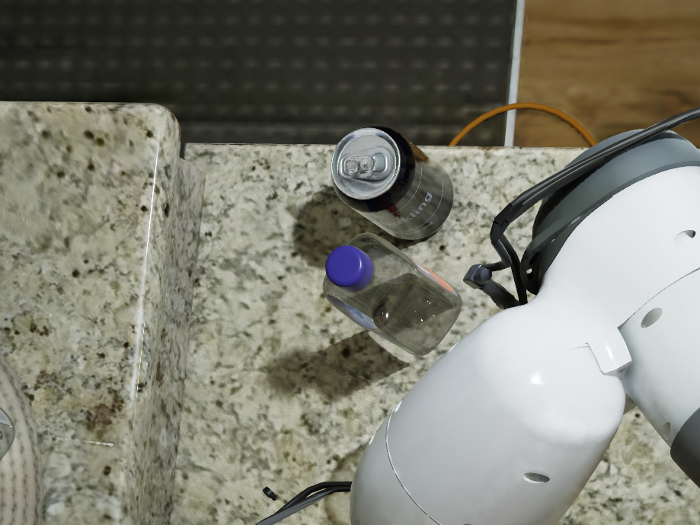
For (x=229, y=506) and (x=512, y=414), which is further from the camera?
(x=229, y=506)

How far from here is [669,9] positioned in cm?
323.5

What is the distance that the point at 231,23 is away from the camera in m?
3.402

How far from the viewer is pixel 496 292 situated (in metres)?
1.745

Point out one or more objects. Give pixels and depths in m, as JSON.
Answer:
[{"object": "water bottle", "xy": [413, 326], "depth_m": 2.262}, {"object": "drink can", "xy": [405, 190], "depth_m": 2.252}]

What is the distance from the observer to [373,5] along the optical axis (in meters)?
3.349

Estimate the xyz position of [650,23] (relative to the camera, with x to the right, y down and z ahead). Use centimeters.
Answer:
(31.9, -25.4, 323.9)

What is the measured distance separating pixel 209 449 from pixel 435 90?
1.005 m

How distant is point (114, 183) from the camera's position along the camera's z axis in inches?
91.38

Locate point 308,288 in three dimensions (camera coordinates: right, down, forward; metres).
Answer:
(-0.033, 0.020, 2.378)

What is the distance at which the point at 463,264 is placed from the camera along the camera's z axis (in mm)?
2340

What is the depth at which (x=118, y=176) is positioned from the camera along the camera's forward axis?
2.321 metres

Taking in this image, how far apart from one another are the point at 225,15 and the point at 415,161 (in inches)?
46.48

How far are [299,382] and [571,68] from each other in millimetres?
982

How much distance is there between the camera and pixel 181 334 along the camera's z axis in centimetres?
238.8

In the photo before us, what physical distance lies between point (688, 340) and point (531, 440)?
98mm

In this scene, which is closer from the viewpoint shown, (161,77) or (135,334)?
(135,334)

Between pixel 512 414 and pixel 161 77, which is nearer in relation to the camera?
pixel 512 414
